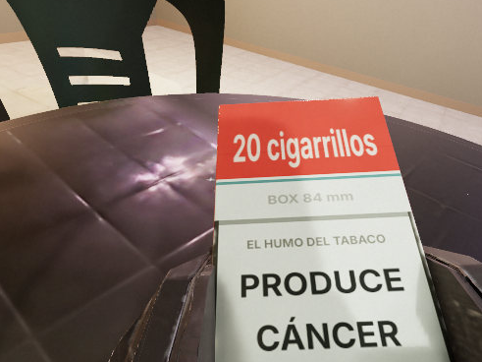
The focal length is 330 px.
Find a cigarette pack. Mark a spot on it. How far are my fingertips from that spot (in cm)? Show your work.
Where the fingertips would meet: pixel (307, 252), depth: about 10.5 cm
Cigarette pack: pixel (306, 269), depth: about 8.3 cm
Forward = object depth - fingertip depth = 8.3 - 10.5 = -2.2 cm
Right of the fingertips: about -0.4 cm
Down from the fingertips: about 0.3 cm
Total distance = sqrt(forward^2 + right^2 + down^2) = sqrt((-2.2)^2 + (-0.4)^2 + 0.3^2) = 2.3 cm
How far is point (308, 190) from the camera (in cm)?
9.4
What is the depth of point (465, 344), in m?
0.068
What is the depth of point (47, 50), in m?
0.651
